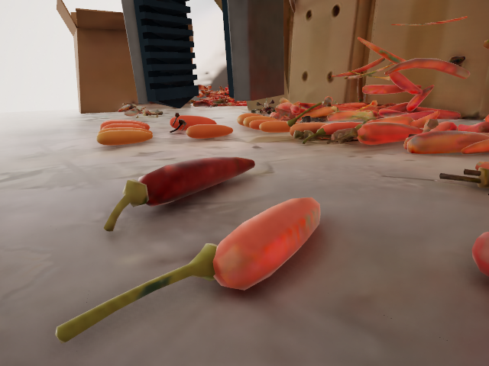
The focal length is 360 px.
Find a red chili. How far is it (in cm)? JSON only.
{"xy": [167, 191], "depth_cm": 11.1}
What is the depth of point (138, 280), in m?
0.071
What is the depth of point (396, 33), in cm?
44.4
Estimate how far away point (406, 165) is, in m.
0.169
